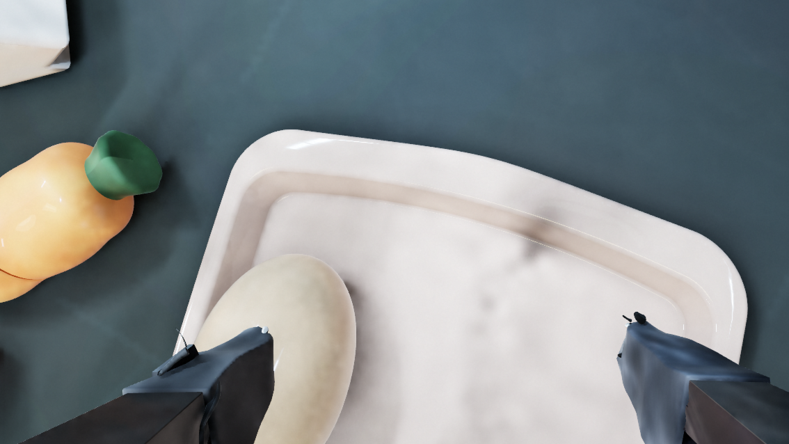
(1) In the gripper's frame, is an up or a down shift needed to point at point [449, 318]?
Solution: Down.
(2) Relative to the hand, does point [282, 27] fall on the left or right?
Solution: Left.
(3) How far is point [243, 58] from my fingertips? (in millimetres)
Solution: 135mm.
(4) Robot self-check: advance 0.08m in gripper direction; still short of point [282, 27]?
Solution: Yes.
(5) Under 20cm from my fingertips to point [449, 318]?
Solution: Yes.
